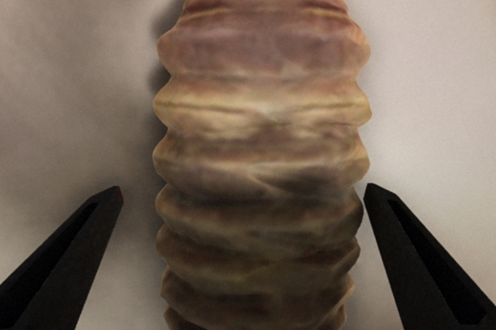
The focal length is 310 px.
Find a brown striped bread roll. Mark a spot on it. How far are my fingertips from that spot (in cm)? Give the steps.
Where the fingertips would meet: at (244, 193), depth ≈ 11.5 cm
Brown striped bread roll: at (230, 123), depth ≈ 8.8 cm
Ahead = object depth − fingertip depth = 8.8 − 11.5 = -2.7 cm
Right of the fingertips ≈ -0.3 cm
Down from the fingertips ≈ -2.5 cm
Distance = √(ahead² + right² + down²) = √((-2.7)² + (-0.3)² + (-2.5)²) = 3.7 cm
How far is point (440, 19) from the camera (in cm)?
12.2
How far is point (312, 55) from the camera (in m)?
0.09
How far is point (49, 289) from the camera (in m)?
0.07
